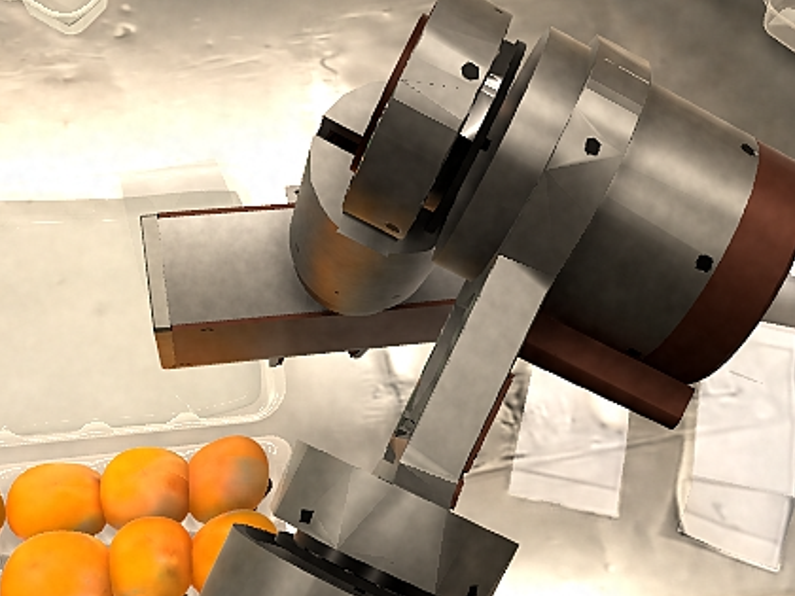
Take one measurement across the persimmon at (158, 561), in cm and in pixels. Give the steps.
Real span ≈ 4.0 cm
Edge pixels: (109, 561), (192, 561)
Span in pixels = 192 - 109 = 83 px
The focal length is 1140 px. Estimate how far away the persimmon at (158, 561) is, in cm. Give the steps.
Depth = focal length · real span / span in pixels = 1140 · 4.0 / 83 = 54.9 cm
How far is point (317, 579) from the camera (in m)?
0.257
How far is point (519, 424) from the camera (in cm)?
68.7
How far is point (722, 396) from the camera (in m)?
0.708
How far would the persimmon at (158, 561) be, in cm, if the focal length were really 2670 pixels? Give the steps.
Depth = focal length · real span / span in pixels = 2670 · 4.0 / 83 = 128.7 cm
